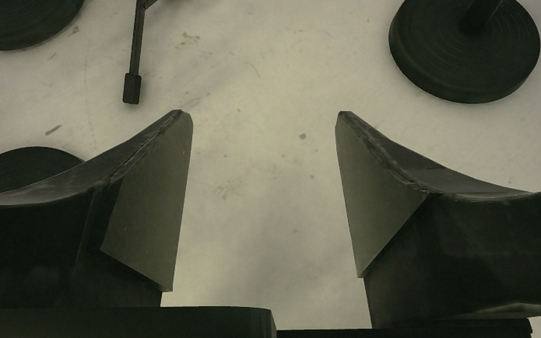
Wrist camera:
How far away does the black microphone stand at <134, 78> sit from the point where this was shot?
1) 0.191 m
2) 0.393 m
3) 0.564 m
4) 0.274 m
4
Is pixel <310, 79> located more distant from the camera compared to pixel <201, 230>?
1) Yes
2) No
1
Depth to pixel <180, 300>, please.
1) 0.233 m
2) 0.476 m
1
